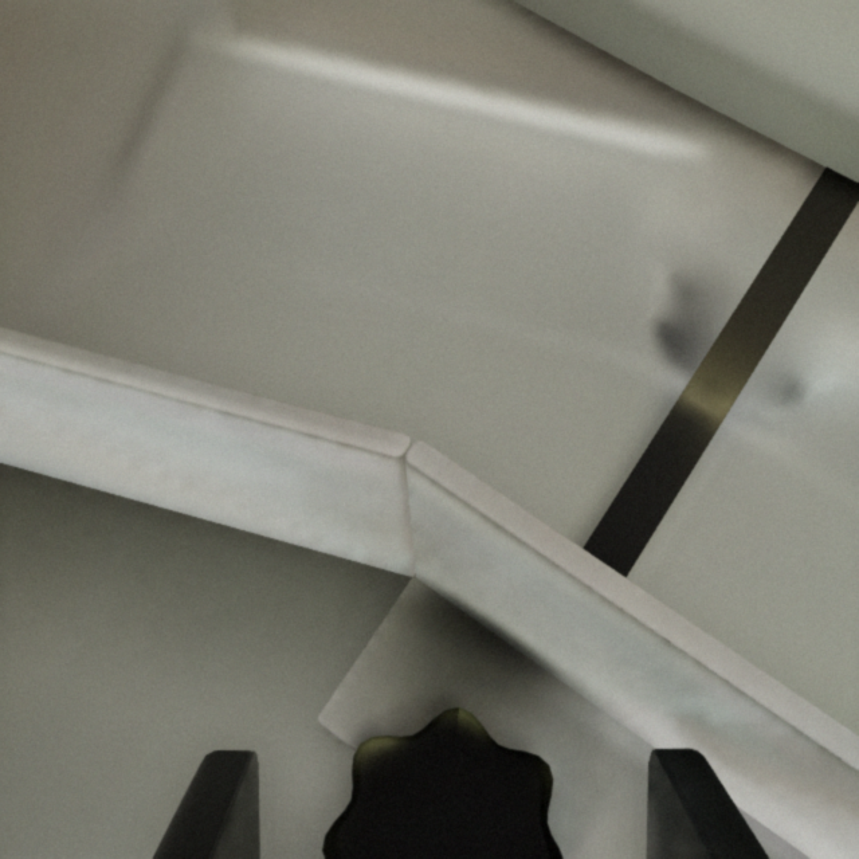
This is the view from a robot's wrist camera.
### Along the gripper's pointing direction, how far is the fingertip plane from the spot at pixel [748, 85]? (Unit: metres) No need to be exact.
roughly 0.07 metres

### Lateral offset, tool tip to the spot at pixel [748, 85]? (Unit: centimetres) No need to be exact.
5 centimetres right

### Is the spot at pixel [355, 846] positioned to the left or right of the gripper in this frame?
left

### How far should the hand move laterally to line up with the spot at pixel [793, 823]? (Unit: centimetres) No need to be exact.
4 centimetres right

